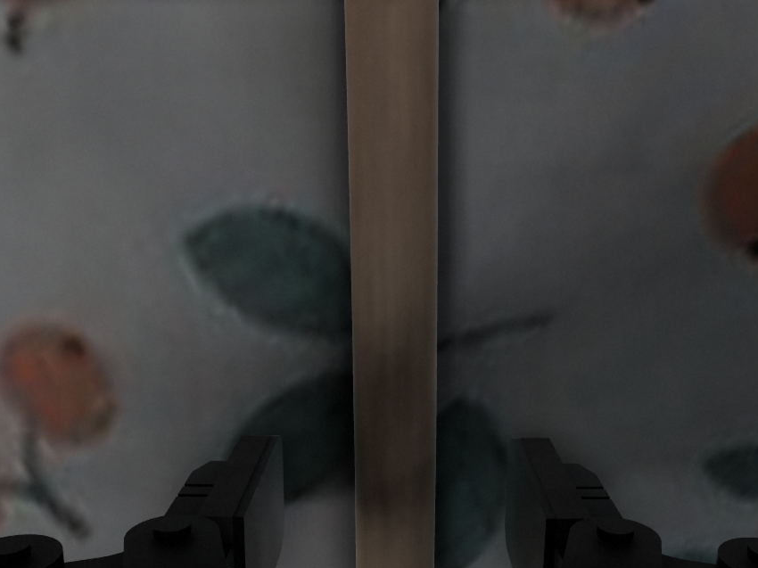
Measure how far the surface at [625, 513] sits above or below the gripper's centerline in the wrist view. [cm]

down by 1.2 centimeters

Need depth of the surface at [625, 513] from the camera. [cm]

17.6 centimeters

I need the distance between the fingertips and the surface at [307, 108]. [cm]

7.1 centimeters

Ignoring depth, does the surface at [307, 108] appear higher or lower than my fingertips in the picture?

higher

